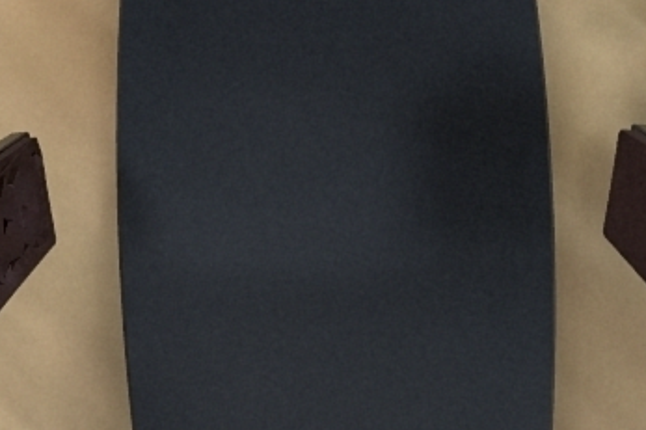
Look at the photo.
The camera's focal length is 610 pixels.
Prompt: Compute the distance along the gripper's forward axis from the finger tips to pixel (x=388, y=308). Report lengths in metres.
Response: 0.009 metres more.

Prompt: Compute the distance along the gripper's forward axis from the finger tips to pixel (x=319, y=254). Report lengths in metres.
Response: 0.013 metres more.

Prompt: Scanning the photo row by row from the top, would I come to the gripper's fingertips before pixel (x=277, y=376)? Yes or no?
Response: Yes.

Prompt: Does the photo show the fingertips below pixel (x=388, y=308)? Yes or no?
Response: No.

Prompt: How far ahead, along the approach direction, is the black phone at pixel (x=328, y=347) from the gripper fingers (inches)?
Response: Roughly 0.2 inches ahead of the tips.

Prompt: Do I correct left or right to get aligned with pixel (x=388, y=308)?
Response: Going by the photo, right.

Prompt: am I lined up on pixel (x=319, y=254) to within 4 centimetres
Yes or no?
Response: Yes

